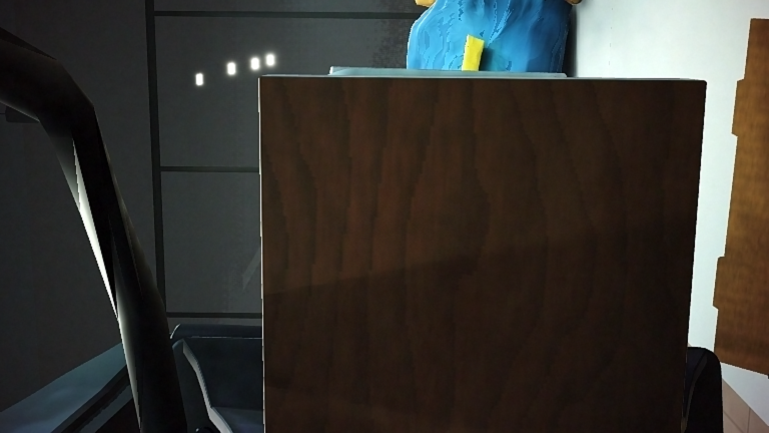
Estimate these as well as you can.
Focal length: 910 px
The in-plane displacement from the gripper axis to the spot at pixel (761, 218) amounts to 13 cm to the right and 6 cm down.
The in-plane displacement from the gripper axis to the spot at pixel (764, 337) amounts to 14 cm to the right and 10 cm down.
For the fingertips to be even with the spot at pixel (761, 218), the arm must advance 22 cm.
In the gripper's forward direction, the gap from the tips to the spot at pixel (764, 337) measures 21 cm.
